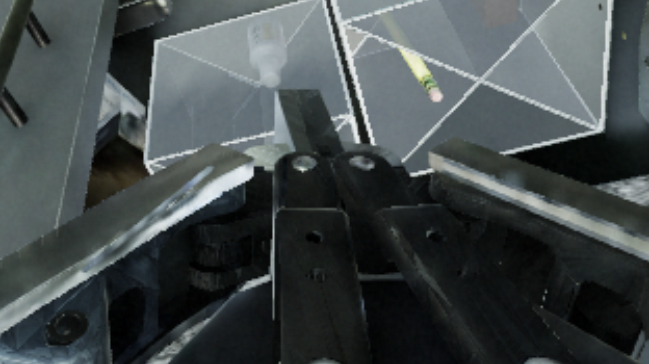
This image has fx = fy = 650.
depth from camera for pixel (169, 221)
In inches, please. Answer in a sentence. -> I'd say 4.1 inches.
I'd like to know which is nearer the camera: pixel (464, 173) or pixel (308, 119). Tell me briefly. -> Should be pixel (464, 173).
How long would a straight line from pixel (500, 325) to pixel (308, 119) be in inches? Tell me briefly. -> Somewhere around 2.9 inches.
